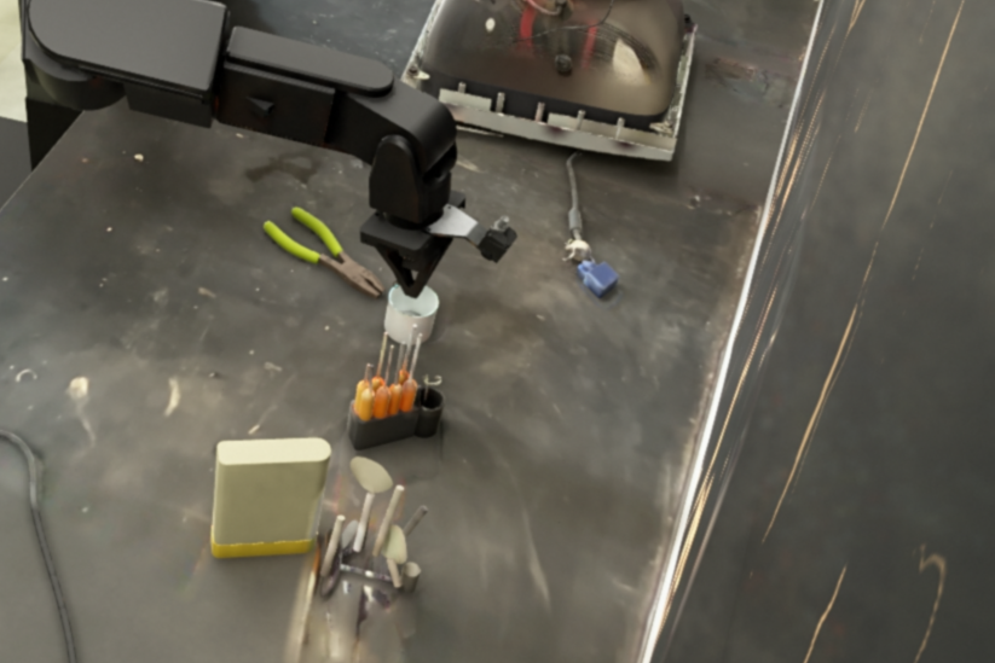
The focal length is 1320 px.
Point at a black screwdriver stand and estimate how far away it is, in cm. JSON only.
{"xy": [426, 425], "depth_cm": 128.1}
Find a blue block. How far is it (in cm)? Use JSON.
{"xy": [588, 271], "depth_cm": 145.4}
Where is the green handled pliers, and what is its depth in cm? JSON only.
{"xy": [365, 278], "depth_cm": 140.3}
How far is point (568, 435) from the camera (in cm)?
132.4
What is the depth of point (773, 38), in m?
1.800
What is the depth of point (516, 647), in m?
1.168
